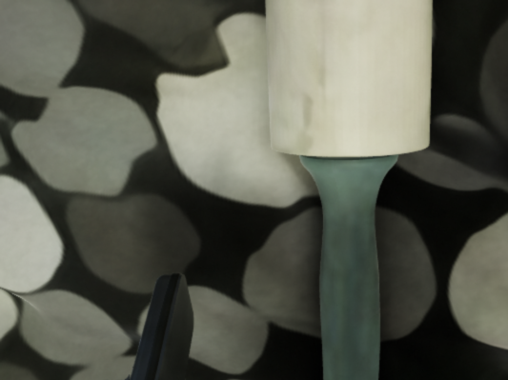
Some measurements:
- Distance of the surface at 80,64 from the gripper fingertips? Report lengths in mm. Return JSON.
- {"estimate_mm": 140}
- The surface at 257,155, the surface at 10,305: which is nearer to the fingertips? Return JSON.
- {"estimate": "surface at 257,155"}
